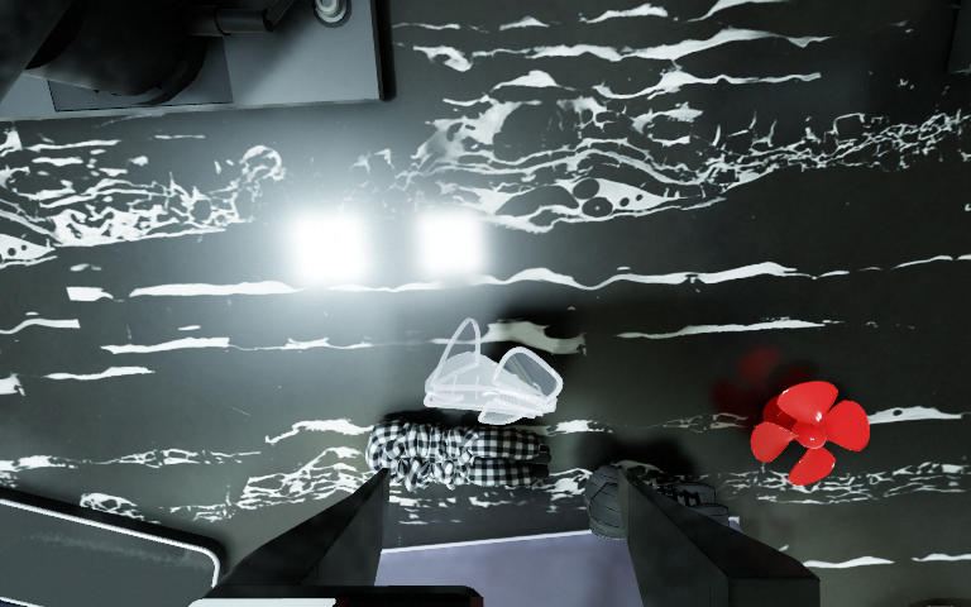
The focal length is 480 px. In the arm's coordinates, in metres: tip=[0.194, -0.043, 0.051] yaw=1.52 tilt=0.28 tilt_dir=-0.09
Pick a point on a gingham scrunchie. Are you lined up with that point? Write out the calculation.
Gingham scrunchie: at (500, 448)
Spot straight below the gripper: (501, 413)
Gap right in the image ≈ -0.001 m
Gap up in the image ≈ -0.015 m
Image right, in the arm's axes = (cos(yaw), sin(yaw)) = (cos(1.52), sin(1.52)) = (0.051, 0.999)
Image up, in the arm's axes = (-sin(yaw), cos(yaw)) = (-0.999, 0.051)
Move = gap right × image right + gap up × image up = -0.001 × (0.051, 0.999) + (-0.015) × (-0.999, 0.051) = (0.015, -0.002) m
Target = tip + move = (0.194, -0.043) + (0.015, -0.002) = (0.209, -0.045) m
Length of the move = √(0.015² + (-0.002)²) = 0.015 m
Lined up (within 0.02 m)? 0.015 < 0.02, so yes
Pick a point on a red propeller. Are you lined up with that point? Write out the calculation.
Red propeller: at (773, 435)
Spot straight below the gripper: (501, 413)
Gap right in the image ≈ 0.135 m
Gap up in the image ≈ -0.005 m
Image right, in the arm's axes = (cos(yaw), sin(yaw)) = (cos(1.52), sin(1.52)) = (0.051, 0.999)
Image up, in the arm's axes = (-sin(yaw), cos(yaw)) = (-0.999, 0.051)
Move = gap right × image right + gap up × image up = 0.135 × (0.051, 0.999) + (-0.005) × (-0.999, 0.051) = (0.012, 0.135) m
Target = tip + move = (0.194, -0.043) + (0.012, 0.135) = (0.206, 0.092) m
Length of the move = √(0.012² + 0.135²) = 0.136 m
Lined up (within 0.02 m)? 0.136 ≥ 0.02, so no
